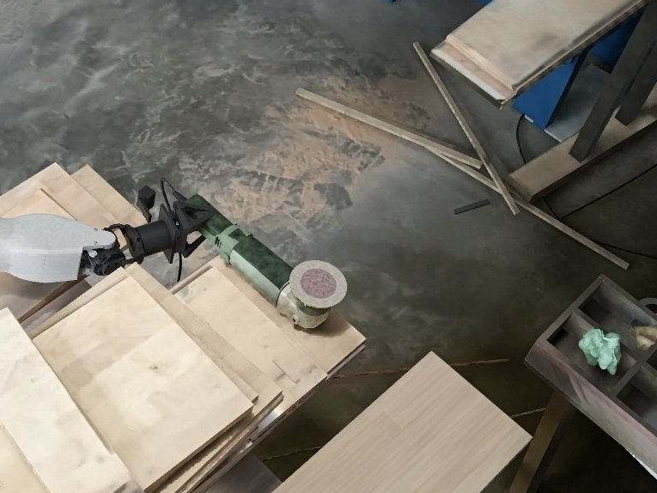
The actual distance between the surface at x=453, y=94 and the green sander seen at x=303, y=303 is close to 1.99 meters.
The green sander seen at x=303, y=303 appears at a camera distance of 1.81 meters.
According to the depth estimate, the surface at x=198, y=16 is 3.66 meters from the camera.
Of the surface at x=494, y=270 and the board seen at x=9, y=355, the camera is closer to the board seen at x=9, y=355.
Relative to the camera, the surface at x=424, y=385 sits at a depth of 1.87 meters.
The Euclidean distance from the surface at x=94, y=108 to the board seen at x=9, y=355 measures 1.92 meters.
